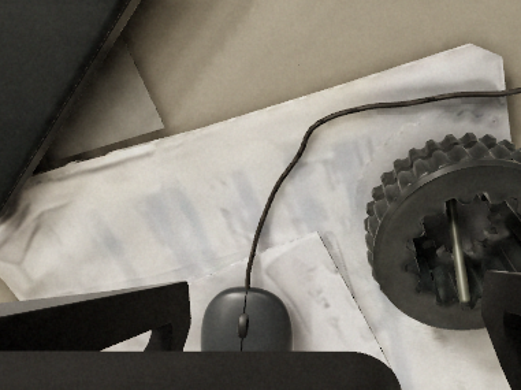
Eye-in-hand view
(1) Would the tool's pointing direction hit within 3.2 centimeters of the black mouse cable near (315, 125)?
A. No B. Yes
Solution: A. No
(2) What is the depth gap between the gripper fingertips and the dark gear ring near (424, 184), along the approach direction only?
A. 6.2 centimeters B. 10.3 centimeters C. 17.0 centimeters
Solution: A. 6.2 centimeters
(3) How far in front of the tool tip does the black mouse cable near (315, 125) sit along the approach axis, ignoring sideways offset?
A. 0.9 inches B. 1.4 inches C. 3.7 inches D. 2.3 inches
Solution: C. 3.7 inches
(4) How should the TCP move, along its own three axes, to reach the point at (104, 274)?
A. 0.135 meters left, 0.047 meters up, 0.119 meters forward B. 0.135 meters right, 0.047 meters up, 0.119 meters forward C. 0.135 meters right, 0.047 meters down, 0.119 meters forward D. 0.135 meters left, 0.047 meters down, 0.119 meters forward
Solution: D. 0.135 meters left, 0.047 meters down, 0.119 meters forward
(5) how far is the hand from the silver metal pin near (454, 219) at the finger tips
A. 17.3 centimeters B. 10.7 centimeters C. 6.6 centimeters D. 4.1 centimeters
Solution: B. 10.7 centimeters
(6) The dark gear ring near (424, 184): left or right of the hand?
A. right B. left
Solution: A. right
